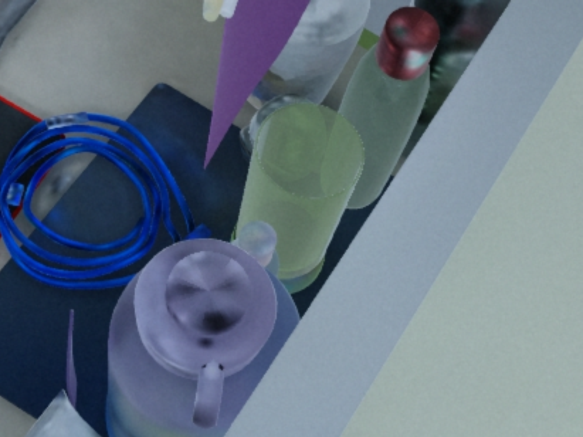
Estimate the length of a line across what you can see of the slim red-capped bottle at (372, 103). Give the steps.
Real span ≈ 5.5 cm
Edges: (346, 92), (416, 122)
Apparent span = √((416 − 346)² + (122 − 92)²) = 76 px
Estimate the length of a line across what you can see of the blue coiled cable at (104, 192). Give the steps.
Real span ≈ 14.1 cm
Edges: (11, 256), (158, 156)
Apparent span = √((158 − 11)² + (256 − 156)²) = 178 px
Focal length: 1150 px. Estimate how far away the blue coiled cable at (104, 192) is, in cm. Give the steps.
Depth = focal length × real span / apparent span = 1150 × 14.1 / 178 = 91.1 cm
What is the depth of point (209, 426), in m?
0.63
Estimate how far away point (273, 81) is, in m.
0.90
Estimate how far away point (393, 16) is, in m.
0.76
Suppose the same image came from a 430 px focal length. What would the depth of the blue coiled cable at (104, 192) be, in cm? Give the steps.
Depth = focal length × real span / apparent span = 430 × 14.1 / 178 = 34.1 cm
